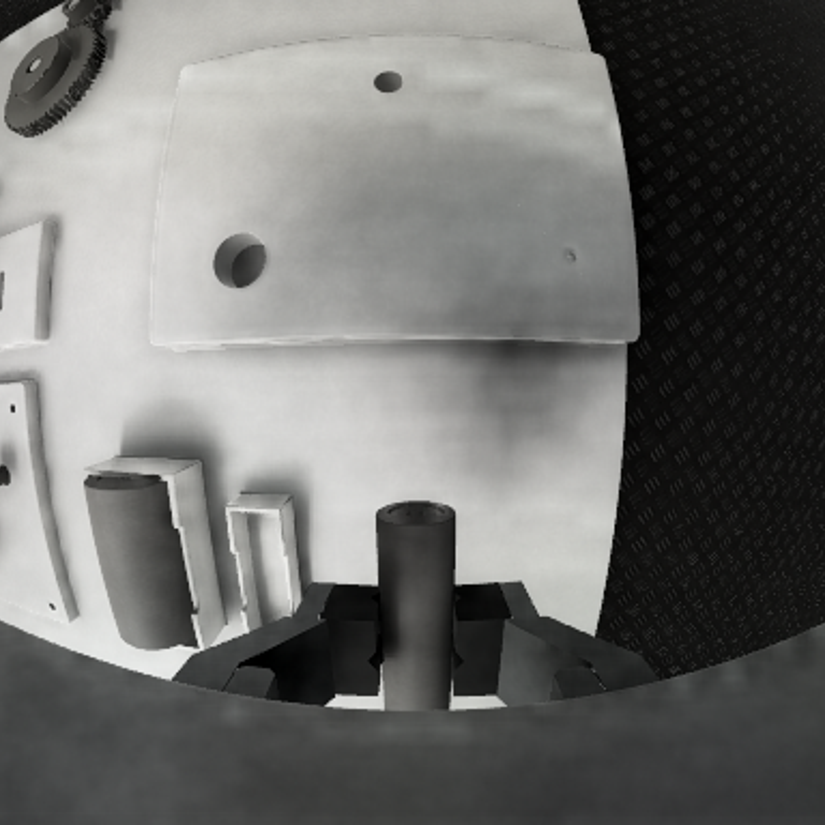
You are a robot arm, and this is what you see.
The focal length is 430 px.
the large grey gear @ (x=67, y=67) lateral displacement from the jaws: 15.6cm to the left
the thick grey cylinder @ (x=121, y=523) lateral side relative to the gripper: Left
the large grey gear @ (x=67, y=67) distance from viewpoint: 10.7cm
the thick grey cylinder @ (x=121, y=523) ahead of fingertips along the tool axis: 1.7cm
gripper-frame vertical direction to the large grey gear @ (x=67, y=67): Up
